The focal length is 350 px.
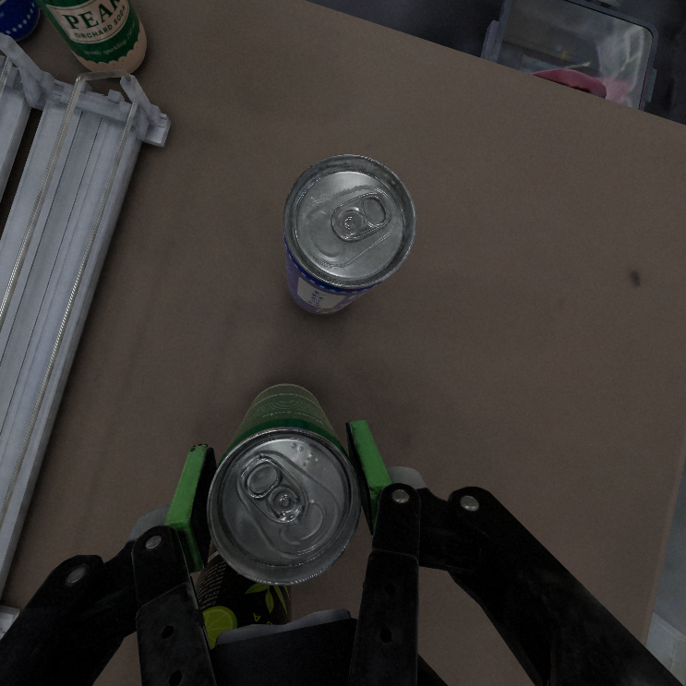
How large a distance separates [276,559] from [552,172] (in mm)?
331

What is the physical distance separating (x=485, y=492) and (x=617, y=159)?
327mm

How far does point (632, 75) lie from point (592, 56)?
160mm

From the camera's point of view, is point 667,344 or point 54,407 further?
point 667,344

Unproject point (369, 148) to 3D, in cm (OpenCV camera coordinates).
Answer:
(1.9, -15.2, 26.6)

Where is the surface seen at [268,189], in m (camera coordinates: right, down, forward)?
(-0.058, -0.117, 0.254)

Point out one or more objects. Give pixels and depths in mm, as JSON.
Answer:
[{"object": "blue can", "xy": [350, 230], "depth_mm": 134}]

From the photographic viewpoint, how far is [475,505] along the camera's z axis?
4.00 inches

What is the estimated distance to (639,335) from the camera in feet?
0.99

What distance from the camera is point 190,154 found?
0.24 metres

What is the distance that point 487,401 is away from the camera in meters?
0.28

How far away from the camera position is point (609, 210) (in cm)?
29.7

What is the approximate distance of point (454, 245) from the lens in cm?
27.7

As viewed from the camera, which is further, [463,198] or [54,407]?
[463,198]

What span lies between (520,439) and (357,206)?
0.781 ft

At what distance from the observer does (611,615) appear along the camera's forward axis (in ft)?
0.25

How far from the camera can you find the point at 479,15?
123.8 centimetres
